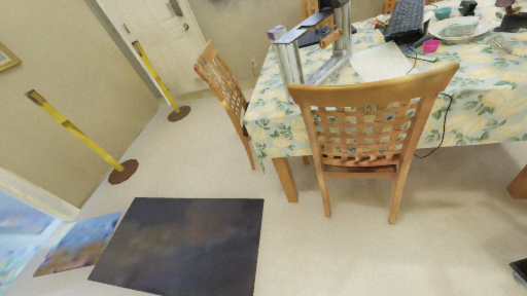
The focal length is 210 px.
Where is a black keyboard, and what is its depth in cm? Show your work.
Position in the image: (407, 12)
Endpoints: (390, 19), (423, 19)
Apparent size = 423 − 390 = 33 px
Real size ≈ 14.8 cm
Depth = focal length × real size / apparent size = 210 × 14.8 / 33 = 94.2 cm
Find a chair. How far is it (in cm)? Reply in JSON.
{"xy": [395, 160], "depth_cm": 86.7}
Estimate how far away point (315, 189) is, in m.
1.465
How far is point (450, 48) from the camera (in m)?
0.883
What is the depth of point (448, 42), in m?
0.918
